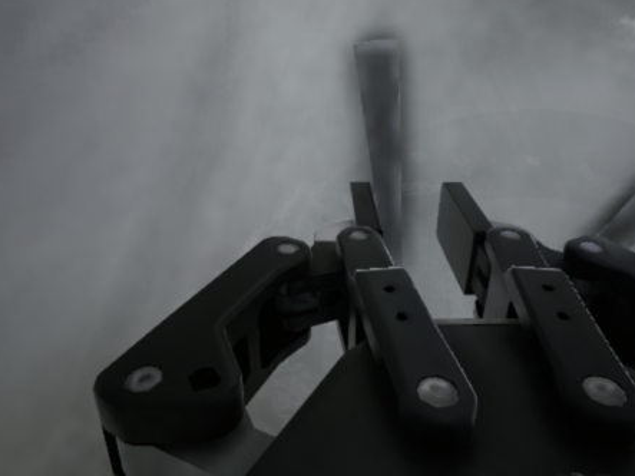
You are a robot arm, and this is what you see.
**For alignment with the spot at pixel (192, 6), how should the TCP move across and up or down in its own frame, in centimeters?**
Left by 6.7 cm, up by 6.6 cm.

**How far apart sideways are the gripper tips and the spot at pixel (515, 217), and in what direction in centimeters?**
Right by 5.8 cm.

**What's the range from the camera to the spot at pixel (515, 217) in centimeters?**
About 22.1 cm.

